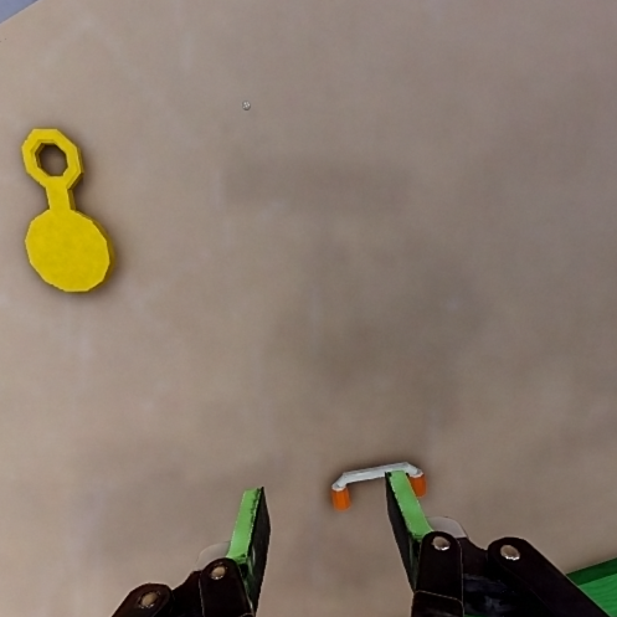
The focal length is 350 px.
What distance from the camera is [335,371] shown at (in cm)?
18.8

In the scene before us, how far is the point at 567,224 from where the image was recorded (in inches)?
7.10

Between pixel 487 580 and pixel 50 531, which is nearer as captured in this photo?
pixel 487 580

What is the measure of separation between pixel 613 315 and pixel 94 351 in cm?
27.8

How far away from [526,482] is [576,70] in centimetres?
21.5

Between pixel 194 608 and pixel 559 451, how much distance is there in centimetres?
21.5

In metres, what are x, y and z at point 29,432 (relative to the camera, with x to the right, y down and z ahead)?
(-0.154, 0.072, 0.191)

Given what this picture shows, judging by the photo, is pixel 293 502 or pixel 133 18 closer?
pixel 133 18

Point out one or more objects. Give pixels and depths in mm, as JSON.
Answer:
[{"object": "round tag", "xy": [62, 263], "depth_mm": 175}]

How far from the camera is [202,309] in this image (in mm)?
184

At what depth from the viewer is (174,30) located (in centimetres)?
17.2

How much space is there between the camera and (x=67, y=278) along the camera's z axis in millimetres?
176

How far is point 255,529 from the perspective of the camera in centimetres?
11.3

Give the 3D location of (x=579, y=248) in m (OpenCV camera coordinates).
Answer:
(0.139, -0.027, 0.181)

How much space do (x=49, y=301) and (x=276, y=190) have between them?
0.125 metres

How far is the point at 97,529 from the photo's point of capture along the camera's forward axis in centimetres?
19.8

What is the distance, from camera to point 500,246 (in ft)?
0.595
